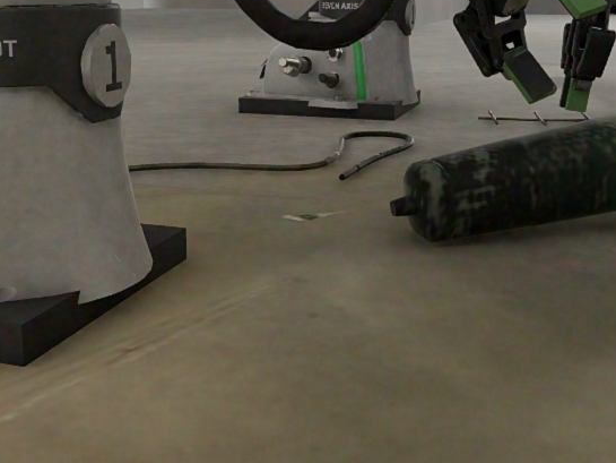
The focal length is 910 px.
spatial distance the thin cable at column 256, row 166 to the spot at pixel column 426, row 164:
259 millimetres
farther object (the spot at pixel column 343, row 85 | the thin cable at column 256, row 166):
the spot at pixel column 343, row 85
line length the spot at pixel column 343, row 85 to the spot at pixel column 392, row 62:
69 millimetres
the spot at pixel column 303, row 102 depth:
1134 millimetres
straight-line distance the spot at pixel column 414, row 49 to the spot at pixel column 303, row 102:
1207 millimetres
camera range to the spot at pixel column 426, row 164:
578 millimetres
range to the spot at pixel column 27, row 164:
419 millimetres
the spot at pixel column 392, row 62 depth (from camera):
1134 millimetres
